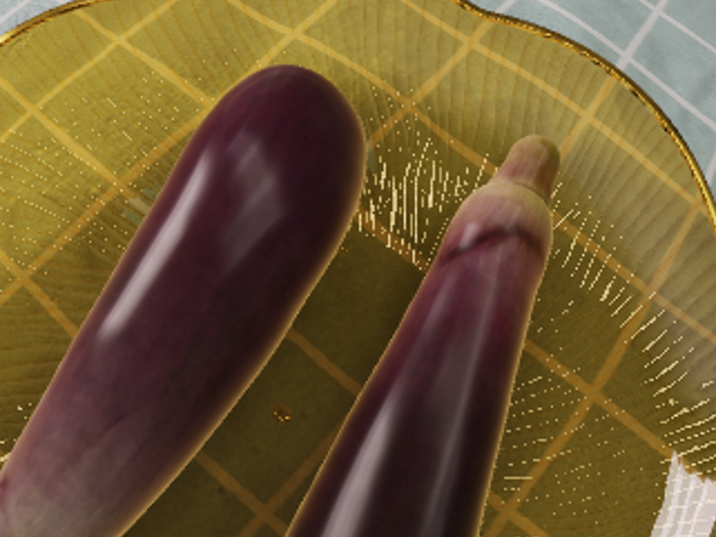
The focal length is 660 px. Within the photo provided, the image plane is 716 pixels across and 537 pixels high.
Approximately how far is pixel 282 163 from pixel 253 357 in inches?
1.66

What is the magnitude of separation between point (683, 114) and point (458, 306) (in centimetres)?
14.0

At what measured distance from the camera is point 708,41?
0.236 m

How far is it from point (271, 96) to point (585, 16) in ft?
0.483

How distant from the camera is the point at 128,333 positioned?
12.2cm

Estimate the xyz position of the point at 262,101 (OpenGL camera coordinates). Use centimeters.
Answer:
(-2.1, 3.8, -14.5)

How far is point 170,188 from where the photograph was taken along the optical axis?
13.6cm

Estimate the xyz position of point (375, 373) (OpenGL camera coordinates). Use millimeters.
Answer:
(4, -23, -143)

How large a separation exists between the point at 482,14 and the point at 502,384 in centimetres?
10.5

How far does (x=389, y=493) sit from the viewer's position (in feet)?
0.400

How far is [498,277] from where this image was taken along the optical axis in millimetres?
146

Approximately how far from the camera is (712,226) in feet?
0.516

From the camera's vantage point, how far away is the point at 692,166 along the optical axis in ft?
0.527

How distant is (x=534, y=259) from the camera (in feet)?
0.501
